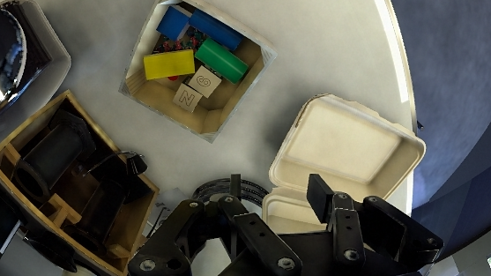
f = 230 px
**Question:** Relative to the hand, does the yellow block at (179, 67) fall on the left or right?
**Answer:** Left, judging by the image.

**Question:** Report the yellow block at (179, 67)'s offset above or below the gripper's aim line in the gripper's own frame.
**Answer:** Shift 0.096 m up.

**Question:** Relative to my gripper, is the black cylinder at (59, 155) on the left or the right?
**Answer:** Pretty sure it's left.

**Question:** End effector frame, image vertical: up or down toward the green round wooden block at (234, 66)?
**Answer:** In the picture, up.

